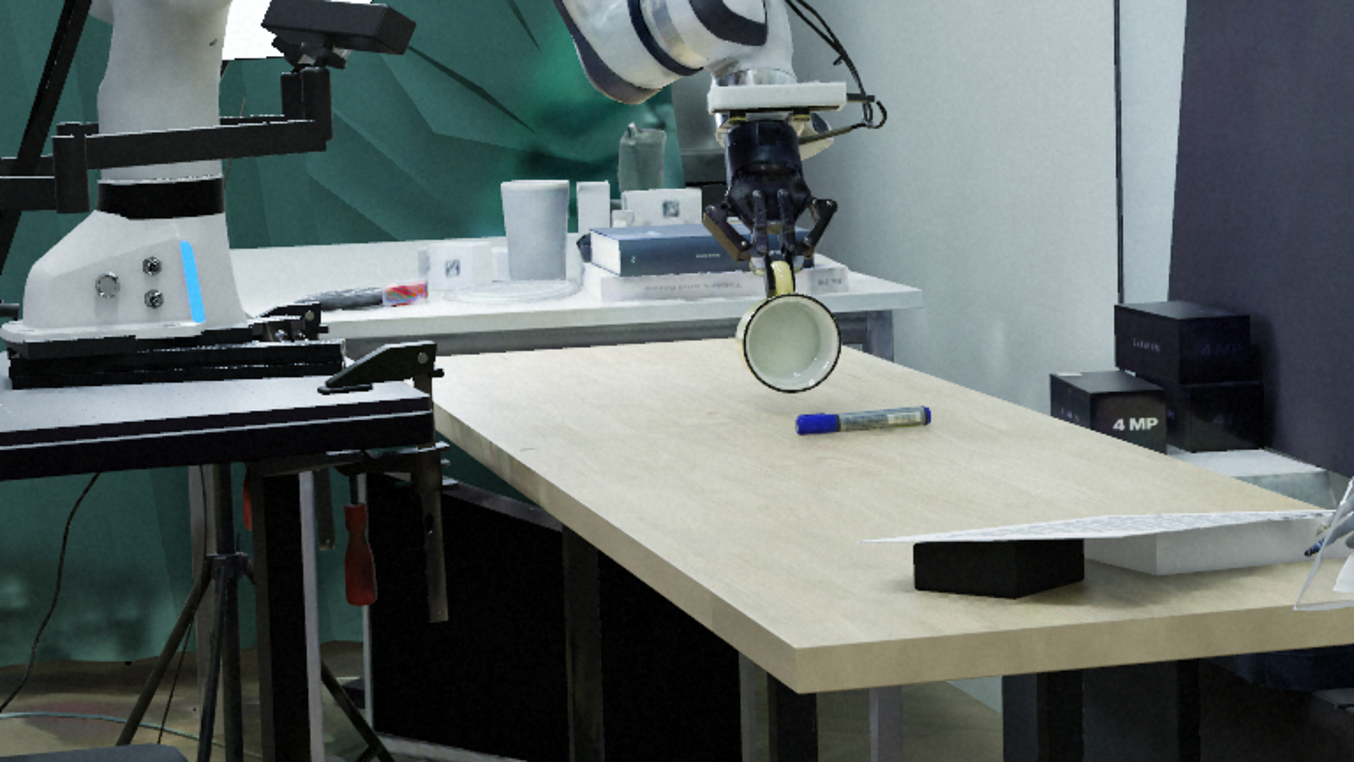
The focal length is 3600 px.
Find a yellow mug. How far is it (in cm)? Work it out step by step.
Location: (767, 348)
Edge pixels: (755, 303), (824, 380)
Span in the image = √((824 - 755)² + (380 - 303)²) = 103 px
True span ≈ 10.6 cm
Depth = focal length × true span / span in the image = 3600 × 10.6 / 103 = 370.5 cm
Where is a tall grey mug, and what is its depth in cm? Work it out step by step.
Location: (535, 223)
Edge pixels: (506, 230), (567, 230)
Span in the image = 567 - 506 = 61 px
True span ≈ 7.7 cm
Depth = focal length × true span / span in the image = 3600 × 7.7 / 61 = 454.4 cm
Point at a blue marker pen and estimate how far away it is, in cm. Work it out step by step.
Location: (907, 413)
Edge pixels: (835, 422), (930, 415)
Span in the image = √((930 - 835)² + (422 - 415)²) = 95 px
True span ≈ 9.1 cm
Depth = focal length × true span / span in the image = 3600 × 9.1 / 95 = 344.8 cm
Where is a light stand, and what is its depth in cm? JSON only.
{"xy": [233, 561], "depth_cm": 432.3}
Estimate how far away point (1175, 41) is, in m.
4.498
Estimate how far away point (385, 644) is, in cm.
519.2
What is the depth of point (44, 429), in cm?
296.7
